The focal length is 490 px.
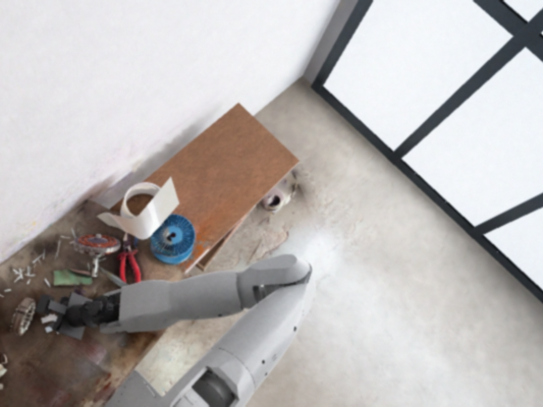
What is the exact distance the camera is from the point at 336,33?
6.724 feet

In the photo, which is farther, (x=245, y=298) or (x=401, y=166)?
(x=401, y=166)

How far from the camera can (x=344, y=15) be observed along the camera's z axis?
1960mm

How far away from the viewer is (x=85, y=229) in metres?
1.431

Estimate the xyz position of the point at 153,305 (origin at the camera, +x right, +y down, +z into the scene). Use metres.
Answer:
(-0.265, 0.229, 1.091)

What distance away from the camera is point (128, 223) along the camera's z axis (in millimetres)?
1371

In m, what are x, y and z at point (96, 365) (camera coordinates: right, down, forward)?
(-0.472, 0.438, 1.310)

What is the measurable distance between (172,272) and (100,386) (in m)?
0.363

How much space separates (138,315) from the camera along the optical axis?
108.4cm

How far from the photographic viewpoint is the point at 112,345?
4.380 feet

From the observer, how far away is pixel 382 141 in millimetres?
2278

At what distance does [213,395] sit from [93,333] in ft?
2.043

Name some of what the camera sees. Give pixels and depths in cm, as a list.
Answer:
- curled white sheet [160, 201]: 139.6 cm
- white sheet roll [146, 186]: 143.5 cm
- red handled pliers [123, 254]: 141.5 cm
- motor stator [105, 242]: 135.9 cm
- stator core [29, 306]: 124.5 cm

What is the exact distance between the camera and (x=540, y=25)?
145.9 centimetres

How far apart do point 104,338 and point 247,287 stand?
507 millimetres

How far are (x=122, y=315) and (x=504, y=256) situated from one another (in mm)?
1782

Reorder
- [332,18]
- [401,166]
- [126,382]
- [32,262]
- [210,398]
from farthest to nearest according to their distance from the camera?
[401,166]
[332,18]
[126,382]
[32,262]
[210,398]

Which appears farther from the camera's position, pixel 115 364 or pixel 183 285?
pixel 115 364
